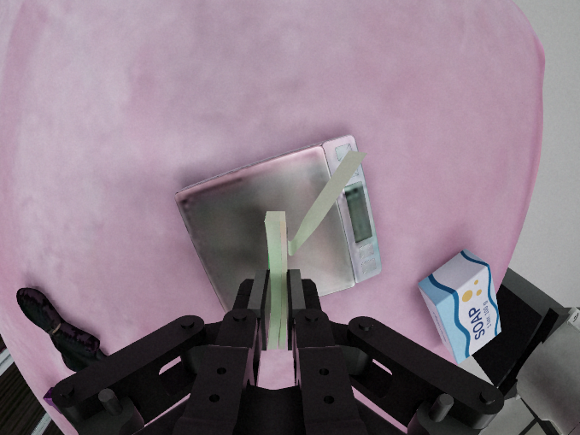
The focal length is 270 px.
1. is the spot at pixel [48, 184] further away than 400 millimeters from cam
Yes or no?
No
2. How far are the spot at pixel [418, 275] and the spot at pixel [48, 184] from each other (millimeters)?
346
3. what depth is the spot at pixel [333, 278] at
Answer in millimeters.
181
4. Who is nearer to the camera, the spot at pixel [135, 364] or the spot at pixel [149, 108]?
spot at pixel [135, 364]
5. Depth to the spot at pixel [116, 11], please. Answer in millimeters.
138
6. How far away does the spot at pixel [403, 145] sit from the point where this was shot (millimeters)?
177
